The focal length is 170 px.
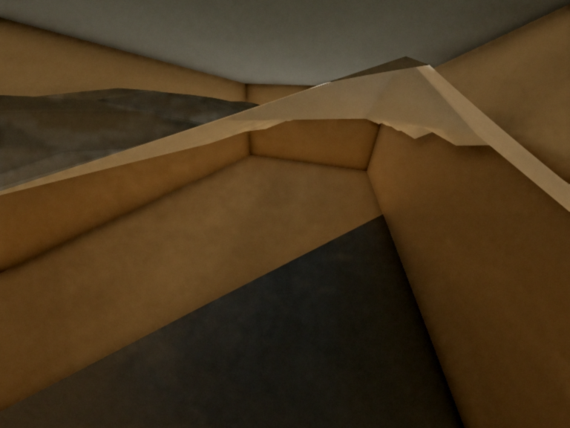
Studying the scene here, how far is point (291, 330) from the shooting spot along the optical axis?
0.240 ft

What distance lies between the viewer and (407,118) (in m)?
0.035

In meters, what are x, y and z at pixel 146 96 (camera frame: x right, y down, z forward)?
(-0.062, -0.053, 0.075)

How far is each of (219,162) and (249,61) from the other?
0.141 m

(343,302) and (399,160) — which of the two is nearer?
(343,302)

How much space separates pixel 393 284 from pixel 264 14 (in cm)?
13.8

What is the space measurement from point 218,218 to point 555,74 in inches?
6.71

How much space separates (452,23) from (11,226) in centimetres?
22.5

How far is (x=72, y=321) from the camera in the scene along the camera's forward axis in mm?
73

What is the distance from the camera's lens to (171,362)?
62 millimetres

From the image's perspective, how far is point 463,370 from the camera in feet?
0.186

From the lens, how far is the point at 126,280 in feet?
0.298

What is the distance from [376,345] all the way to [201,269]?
0.313ft

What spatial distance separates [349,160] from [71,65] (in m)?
0.296

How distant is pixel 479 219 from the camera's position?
0.062m

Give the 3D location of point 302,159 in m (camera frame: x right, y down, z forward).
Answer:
(0.032, -0.099, 0.303)

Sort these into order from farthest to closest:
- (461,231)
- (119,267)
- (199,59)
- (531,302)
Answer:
(199,59) → (119,267) → (461,231) → (531,302)

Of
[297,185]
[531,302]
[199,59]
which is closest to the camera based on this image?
[531,302]

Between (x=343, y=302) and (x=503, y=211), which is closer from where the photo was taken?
(x=503, y=211)

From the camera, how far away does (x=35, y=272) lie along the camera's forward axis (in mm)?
92

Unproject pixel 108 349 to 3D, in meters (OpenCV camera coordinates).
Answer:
(-0.069, 0.053, 0.066)

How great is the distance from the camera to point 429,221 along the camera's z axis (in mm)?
90

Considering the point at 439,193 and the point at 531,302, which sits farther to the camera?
the point at 439,193
